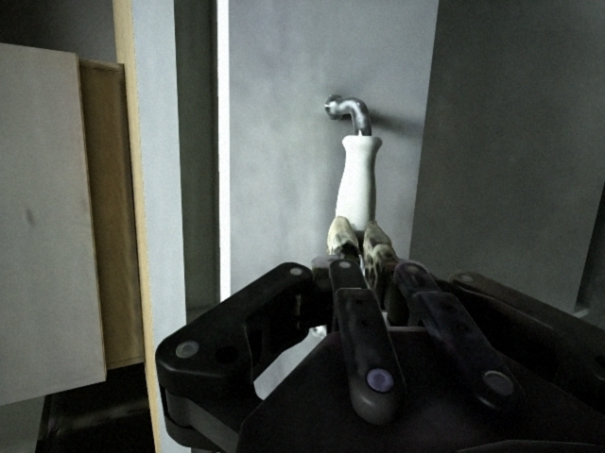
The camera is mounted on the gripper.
Find the depth of the spot at pixel (222, 416). Report lengths in inches. Answer: 3.1
Find the depth of the spot at pixel (530, 357). Report lengths in inches. Answer: 4.5
Find the depth of the spot at pixel (181, 283). Report lengths in inches. Answer: 11.7
